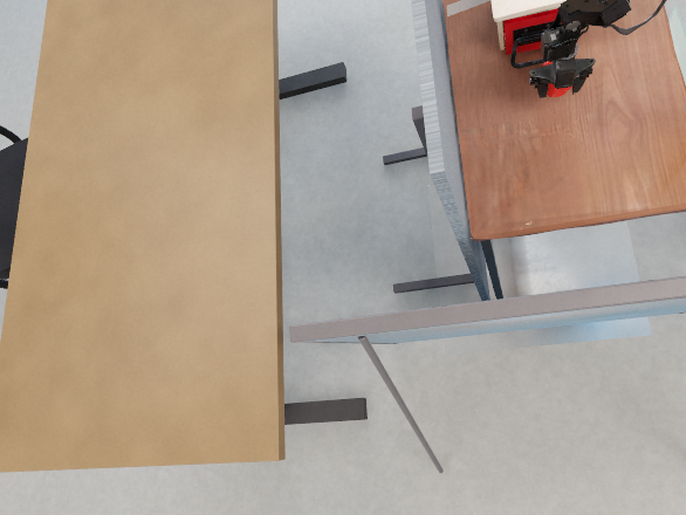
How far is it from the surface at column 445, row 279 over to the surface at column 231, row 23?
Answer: Approx. 0.96 m.
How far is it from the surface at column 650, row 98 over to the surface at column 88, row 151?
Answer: Approx. 1.28 m.
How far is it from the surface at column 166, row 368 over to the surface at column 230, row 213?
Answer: Approx. 0.36 m.
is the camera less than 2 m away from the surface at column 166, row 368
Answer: Yes.
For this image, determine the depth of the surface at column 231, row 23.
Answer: Approx. 1.27 m.
